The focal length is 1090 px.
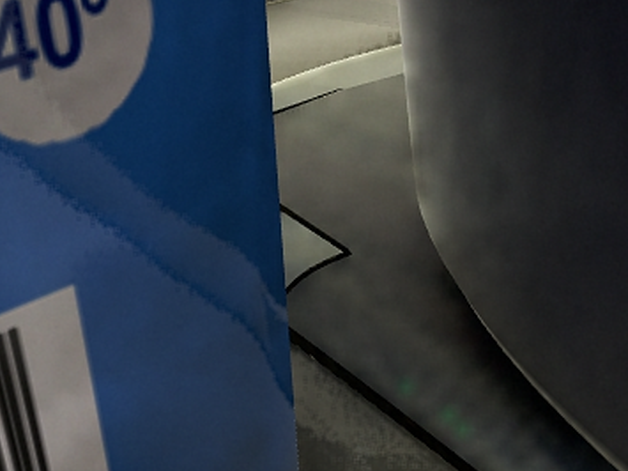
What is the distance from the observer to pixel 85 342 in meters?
0.08

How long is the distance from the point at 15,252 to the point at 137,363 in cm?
1.6

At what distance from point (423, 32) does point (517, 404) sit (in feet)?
0.14

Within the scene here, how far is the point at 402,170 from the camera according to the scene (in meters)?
0.17

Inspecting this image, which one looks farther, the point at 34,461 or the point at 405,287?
the point at 405,287

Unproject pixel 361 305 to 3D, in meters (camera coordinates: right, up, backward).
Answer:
(0.006, -0.009, -0.139)

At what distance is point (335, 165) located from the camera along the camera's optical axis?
0.576ft

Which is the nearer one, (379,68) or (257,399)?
(257,399)

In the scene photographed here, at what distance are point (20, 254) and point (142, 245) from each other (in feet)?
0.03

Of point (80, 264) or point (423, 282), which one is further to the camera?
point (423, 282)

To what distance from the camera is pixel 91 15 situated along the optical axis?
0.238ft

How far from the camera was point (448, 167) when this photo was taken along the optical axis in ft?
0.39

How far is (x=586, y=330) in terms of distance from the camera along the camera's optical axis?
9.8 cm

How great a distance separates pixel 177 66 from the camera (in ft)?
0.26

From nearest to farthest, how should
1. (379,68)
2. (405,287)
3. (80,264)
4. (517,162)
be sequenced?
(80,264) → (517,162) → (405,287) → (379,68)

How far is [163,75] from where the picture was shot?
0.257 feet

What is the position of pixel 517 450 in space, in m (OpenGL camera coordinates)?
(0.021, -0.022, -0.116)

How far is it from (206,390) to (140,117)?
0.087ft

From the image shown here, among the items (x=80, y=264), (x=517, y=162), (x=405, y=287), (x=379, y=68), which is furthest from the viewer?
(x=379, y=68)

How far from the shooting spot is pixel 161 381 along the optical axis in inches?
3.53

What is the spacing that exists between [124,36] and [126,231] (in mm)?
15

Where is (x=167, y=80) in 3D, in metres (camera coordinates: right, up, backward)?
(-0.011, 0.011, -0.079)
